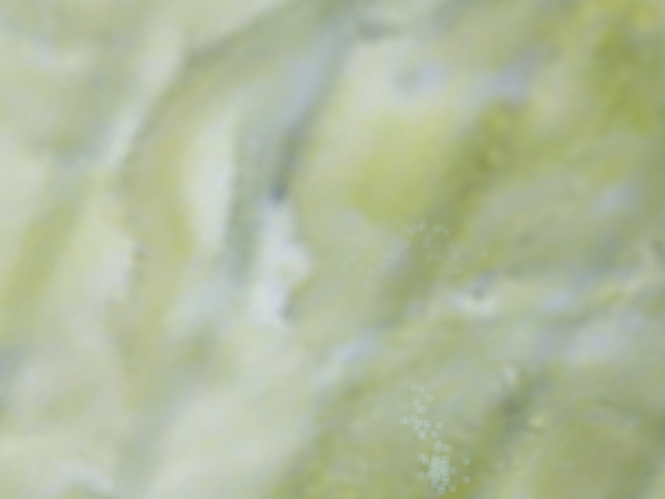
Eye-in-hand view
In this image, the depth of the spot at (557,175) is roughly 0.231 meters.
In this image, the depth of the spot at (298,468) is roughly 0.252 meters.
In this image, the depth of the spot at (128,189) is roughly 0.217 meters.
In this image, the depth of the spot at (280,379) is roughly 0.241 meters.
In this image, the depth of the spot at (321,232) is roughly 0.228 meters.
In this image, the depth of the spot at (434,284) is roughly 0.237 meters.
